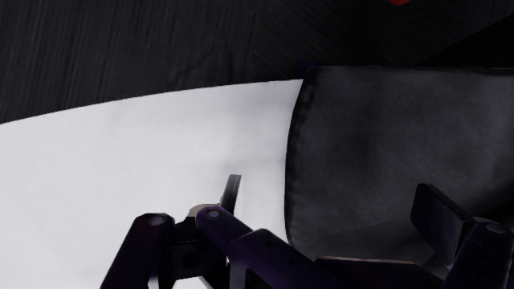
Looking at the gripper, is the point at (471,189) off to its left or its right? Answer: Right.
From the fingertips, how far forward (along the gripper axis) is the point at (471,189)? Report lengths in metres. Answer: 0.032 m.
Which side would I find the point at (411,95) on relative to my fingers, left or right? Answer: Right.
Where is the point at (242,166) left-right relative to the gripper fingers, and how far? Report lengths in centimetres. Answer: 4.5 cm left.
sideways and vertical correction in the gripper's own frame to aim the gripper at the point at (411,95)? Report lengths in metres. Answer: 0.062 m right, then 0.040 m up.
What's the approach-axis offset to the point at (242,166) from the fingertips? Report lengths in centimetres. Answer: 3.4 cm.
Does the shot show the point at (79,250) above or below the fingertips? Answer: Below.
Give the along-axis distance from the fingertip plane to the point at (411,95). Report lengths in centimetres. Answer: 4.9 cm.
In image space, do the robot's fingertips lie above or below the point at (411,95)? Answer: Below.
